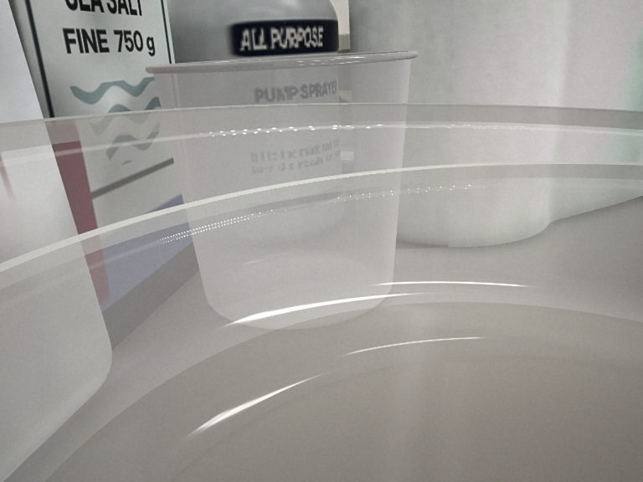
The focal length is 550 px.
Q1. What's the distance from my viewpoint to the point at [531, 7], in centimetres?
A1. 24.9

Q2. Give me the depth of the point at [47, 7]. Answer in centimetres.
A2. 16.5

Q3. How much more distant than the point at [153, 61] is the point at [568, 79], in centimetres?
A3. 6.5

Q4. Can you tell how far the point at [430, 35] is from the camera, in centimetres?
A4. 25.3

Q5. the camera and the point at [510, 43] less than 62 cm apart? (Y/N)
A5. Y

